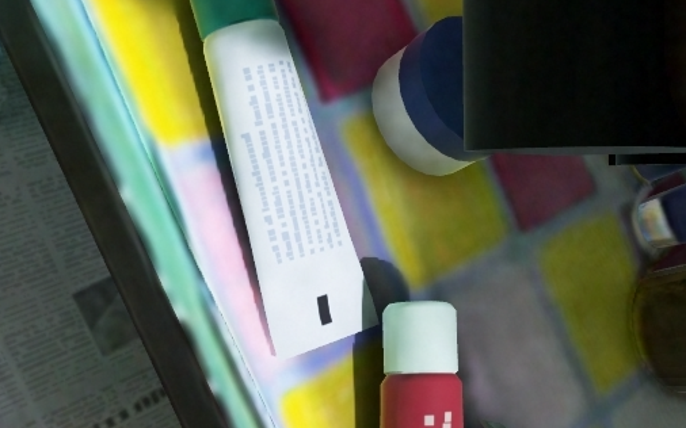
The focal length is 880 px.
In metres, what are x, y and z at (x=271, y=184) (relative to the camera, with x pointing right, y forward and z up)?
(-0.014, 0.180, 0.006)

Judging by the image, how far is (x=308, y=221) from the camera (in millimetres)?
184

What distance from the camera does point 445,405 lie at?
0.179m

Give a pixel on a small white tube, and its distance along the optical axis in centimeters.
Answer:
(328,290), 18.7 centimeters

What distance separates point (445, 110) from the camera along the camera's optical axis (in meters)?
0.194

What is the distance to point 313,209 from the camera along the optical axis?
185mm

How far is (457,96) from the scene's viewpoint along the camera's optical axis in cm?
19.8

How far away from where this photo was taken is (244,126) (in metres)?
0.180

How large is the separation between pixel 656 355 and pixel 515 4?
21.1cm

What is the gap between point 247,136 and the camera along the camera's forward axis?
180 mm

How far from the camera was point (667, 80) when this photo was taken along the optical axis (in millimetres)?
47

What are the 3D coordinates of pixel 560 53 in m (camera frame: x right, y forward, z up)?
(0.011, 0.044, 0.008)

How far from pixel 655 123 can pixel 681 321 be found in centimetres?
19.9
